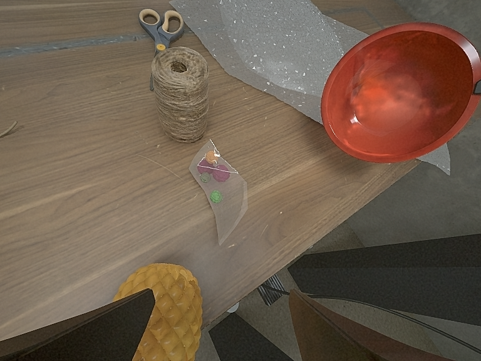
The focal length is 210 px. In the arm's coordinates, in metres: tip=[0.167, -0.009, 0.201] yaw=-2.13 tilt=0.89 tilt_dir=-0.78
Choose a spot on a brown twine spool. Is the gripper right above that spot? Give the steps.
Brown twine spool: at (178, 76)
Going straight down, the gripper lands at: (199, 280)
Offset right in the picture ~ -0.046 m
Offset up in the picture ~ 0.207 m
Picture right, in the arm's axes = (cos(yaw), sin(yaw)) = (cos(-2.13), sin(-2.13)) = (-0.531, -0.848)
Picture up, in the arm's axes = (-sin(yaw), cos(yaw)) = (0.848, -0.531)
Move = offset right * picture right + offset up * picture up = -0.046 * (-0.531, -0.848) + 0.207 * (0.848, -0.531) = (0.200, -0.071) m
Goal = tip + move = (0.167, -0.009) + (0.200, -0.071) = (0.367, -0.080) m
Distance to move = sqrt(0.200**2 + (-0.071)**2) = 0.212 m
Lined up (within 0.02 m)? 0.212 >= 0.02, so no
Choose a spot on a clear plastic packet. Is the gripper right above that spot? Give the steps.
Clear plastic packet: at (213, 175)
Going straight down, the gripper lands at: (199, 280)
Offset right in the picture ~ 0.005 m
Offset up in the picture ~ 0.124 m
Picture right, in the arm's axes = (cos(yaw), sin(yaw)) = (cos(-2.13), sin(-2.13)) = (-0.531, -0.848)
Picture up, in the arm's axes = (-sin(yaw), cos(yaw)) = (0.848, -0.531)
Move = offset right * picture right + offset up * picture up = 0.005 * (-0.531, -0.848) + 0.124 * (0.848, -0.531) = (0.102, -0.070) m
Goal = tip + move = (0.167, -0.009) + (0.102, -0.070) = (0.269, -0.079) m
Distance to move = sqrt(0.102**2 + (-0.070)**2) = 0.124 m
Lined up (within 0.02 m)? 0.124 >= 0.02, so no
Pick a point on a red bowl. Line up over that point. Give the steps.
Red bowl: at (404, 78)
Going straight down, the gripper lands at: (199, 280)
Offset right in the picture ~ 0.254 m
Offset up in the picture ~ 0.258 m
Picture right, in the arm's axes = (cos(yaw), sin(yaw)) = (cos(-2.13), sin(-2.13)) = (-0.531, -0.848)
Picture up, in the arm's axes = (-sin(yaw), cos(yaw)) = (0.848, -0.531)
Move = offset right * picture right + offset up * picture up = 0.254 * (-0.531, -0.848) + 0.258 * (0.848, -0.531) = (0.084, -0.352) m
Goal = tip + move = (0.167, -0.009) + (0.084, -0.352) = (0.251, -0.361) m
Distance to move = sqrt(0.084**2 + (-0.352)**2) = 0.362 m
Lined up before the move (within 0.02 m)? 0.362 >= 0.02, so no
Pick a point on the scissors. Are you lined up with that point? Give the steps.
Scissors: at (156, 34)
Going straight down, the gripper lands at: (199, 280)
Offset right in the picture ~ -0.109 m
Offset up in the picture ~ 0.408 m
Picture right, in the arm's axes = (cos(yaw), sin(yaw)) = (cos(-2.13), sin(-2.13)) = (-0.531, -0.848)
Picture up, in the arm's axes = (-sin(yaw), cos(yaw)) = (0.848, -0.531)
Move = offset right * picture right + offset up * picture up = -0.109 * (-0.531, -0.848) + 0.408 * (0.848, -0.531) = (0.404, -0.124) m
Goal = tip + move = (0.167, -0.009) + (0.404, -0.124) = (0.571, -0.133) m
Distance to move = sqrt(0.404**2 + (-0.124)**2) = 0.423 m
Lined up (within 0.02 m)? 0.423 >= 0.02, so no
